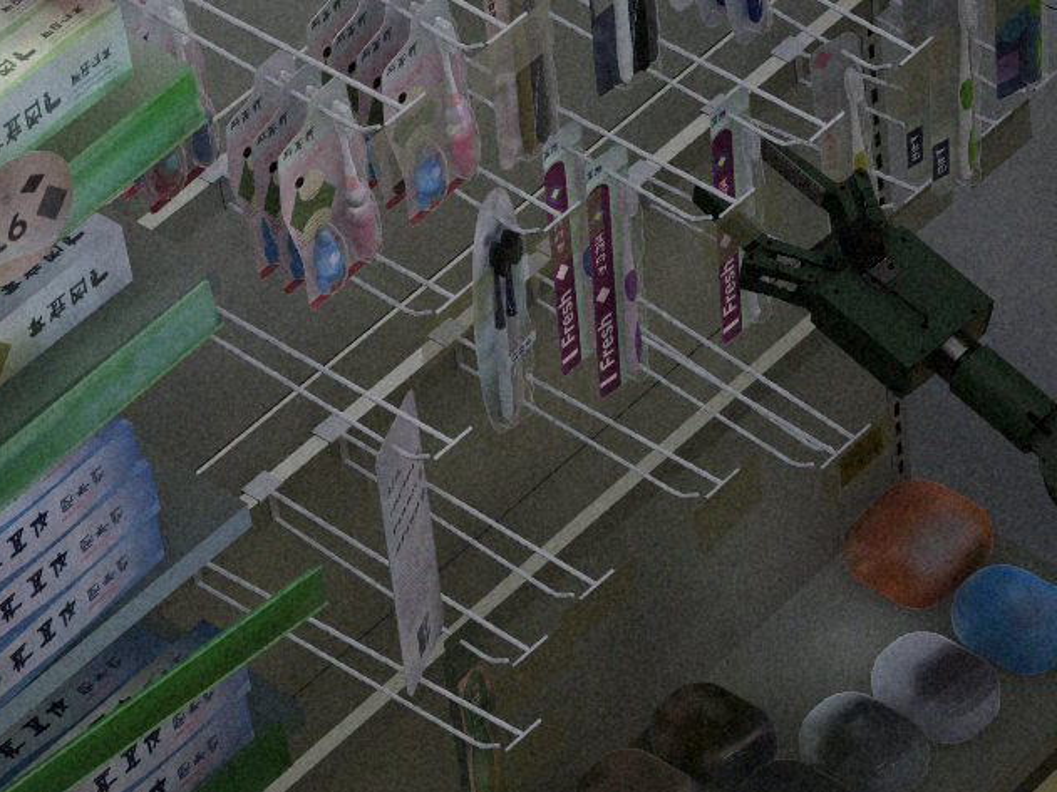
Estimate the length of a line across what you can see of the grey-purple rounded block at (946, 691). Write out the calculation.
Actual span: about 11.4 cm
Opposite edges: (887, 646), (988, 723)
Apparent span = sqrt((988 - 887)^2 + (723 - 646)^2) = 127 px
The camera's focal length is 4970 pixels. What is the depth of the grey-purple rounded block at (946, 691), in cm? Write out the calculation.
Distance from the camera = focal length * actual span / apparent span = 4970 * 11.4 / 127 = 446.1 cm
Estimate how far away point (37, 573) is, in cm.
339.6
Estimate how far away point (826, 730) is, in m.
4.379
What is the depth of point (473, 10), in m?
3.239
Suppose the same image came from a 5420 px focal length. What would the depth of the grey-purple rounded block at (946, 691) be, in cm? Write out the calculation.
Distance from the camera = focal length * actual span / apparent span = 5420 * 11.4 / 127 = 486.5 cm
